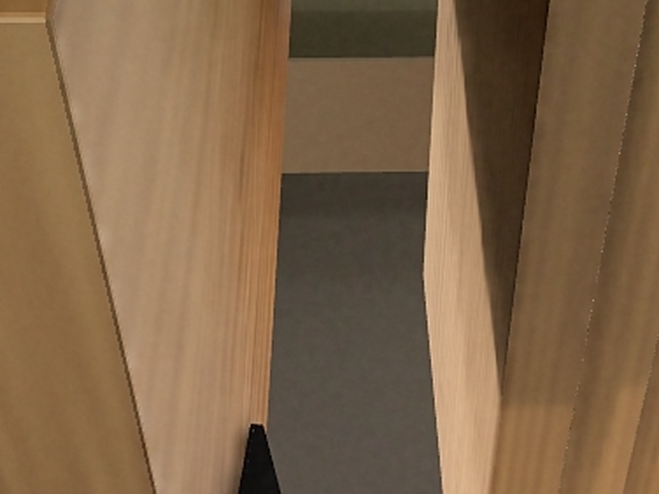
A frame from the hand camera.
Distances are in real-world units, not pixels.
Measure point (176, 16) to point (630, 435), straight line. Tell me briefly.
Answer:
Somewhere around 13.1 cm.
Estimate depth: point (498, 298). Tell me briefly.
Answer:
Its depth is about 19.7 cm.
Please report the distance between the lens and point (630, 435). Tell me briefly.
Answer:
Point (630, 435) sits about 20.7 cm away.
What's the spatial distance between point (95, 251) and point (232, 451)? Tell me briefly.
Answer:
About 7.4 cm apart.
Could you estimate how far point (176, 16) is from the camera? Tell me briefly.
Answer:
It's 9.9 cm away.
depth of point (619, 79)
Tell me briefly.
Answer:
15.7 cm, roughly.
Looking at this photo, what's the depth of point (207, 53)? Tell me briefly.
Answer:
I'd estimate 11.9 cm.
